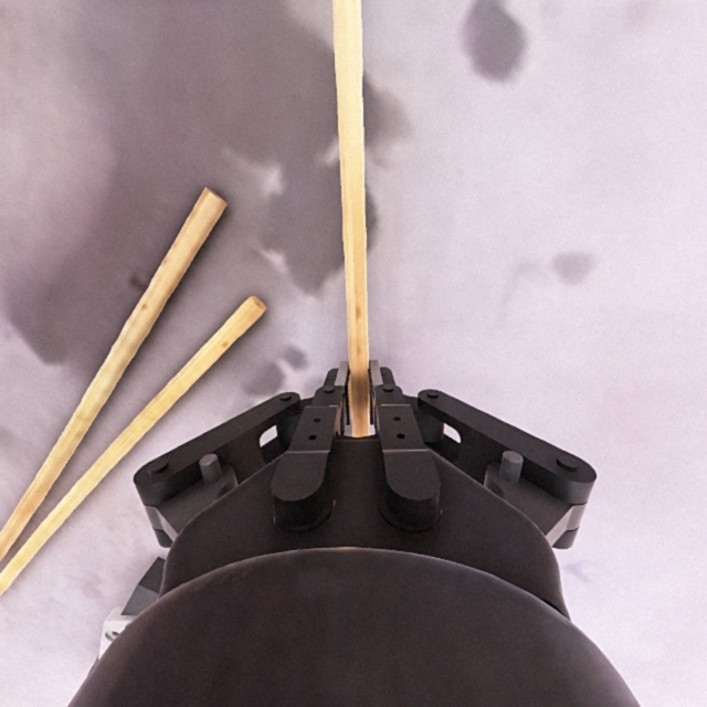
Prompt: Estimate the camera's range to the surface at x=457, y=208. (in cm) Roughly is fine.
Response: 16 centimeters.

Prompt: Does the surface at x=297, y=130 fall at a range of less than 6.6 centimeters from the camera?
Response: Nope.

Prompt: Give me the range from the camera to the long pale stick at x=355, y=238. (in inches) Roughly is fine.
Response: 5 inches.

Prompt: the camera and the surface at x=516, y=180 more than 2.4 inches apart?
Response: Yep.

